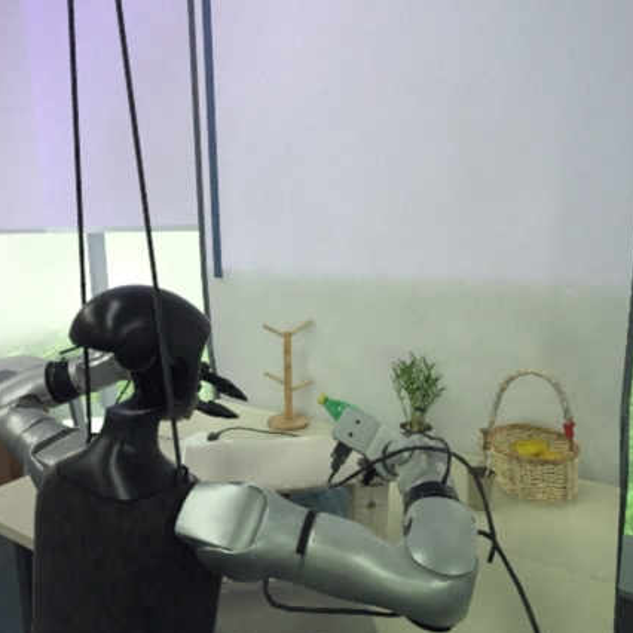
- the wicker basket at pixel 510,471 major axis length (metres): 0.26
- 3D distance between the green potted plant at pixel 407,425 and the wooden mug tree stand at pixel 302,422 (metres): 0.32
